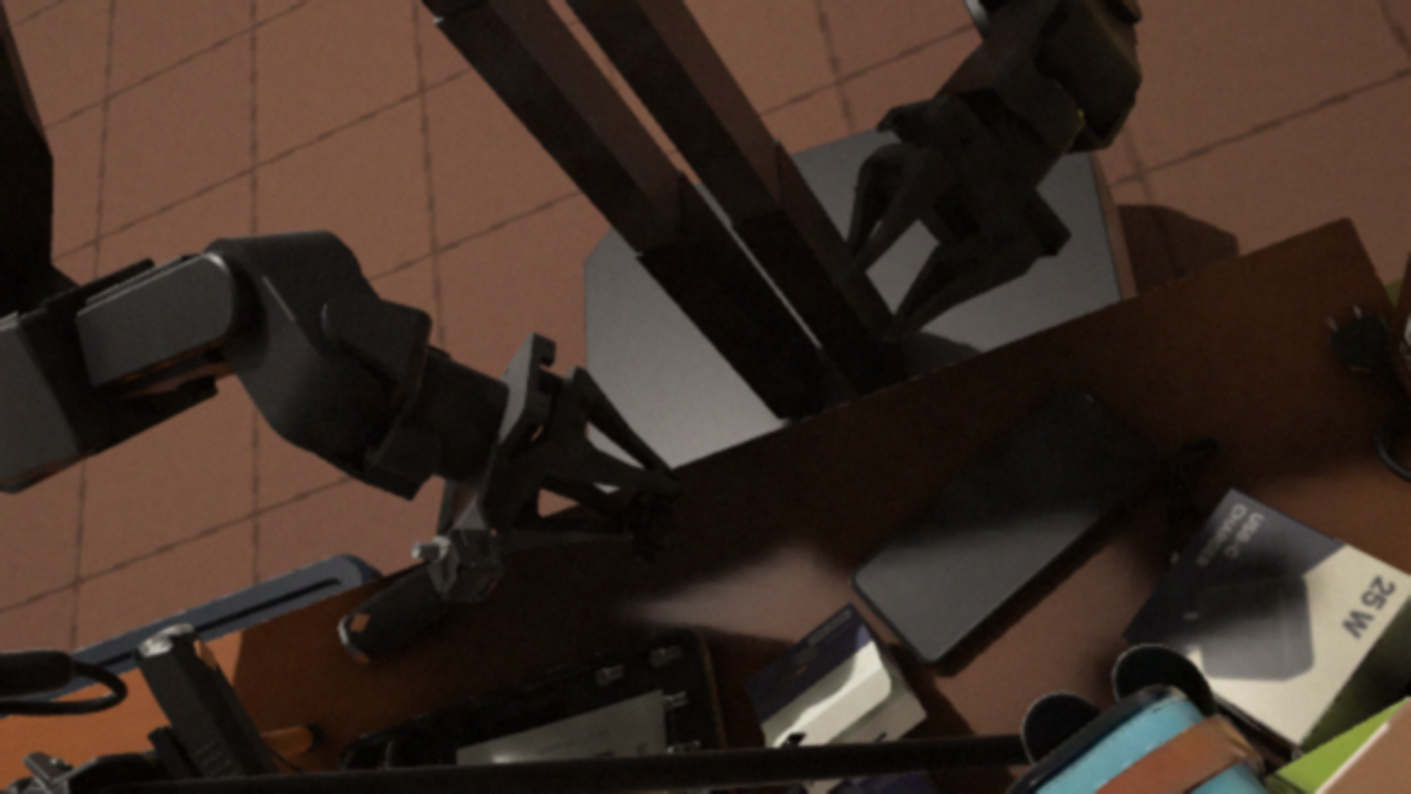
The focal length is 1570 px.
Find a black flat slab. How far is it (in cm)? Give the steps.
Position in the image: (1024, 475)
Opposite edges: (886, 628), (1119, 424)
Apparent span = sqrt((1119 - 886)^2 + (628 - 424)^2) = 310 px
True span: about 17.0 cm
Depth = focal length * true span / apparent span = 1570 * 17.0 / 310 = 86.1 cm
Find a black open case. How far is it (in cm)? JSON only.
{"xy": [688, 669], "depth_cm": 89.1}
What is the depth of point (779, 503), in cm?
93.4
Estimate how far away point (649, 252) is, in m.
1.388
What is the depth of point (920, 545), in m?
0.874
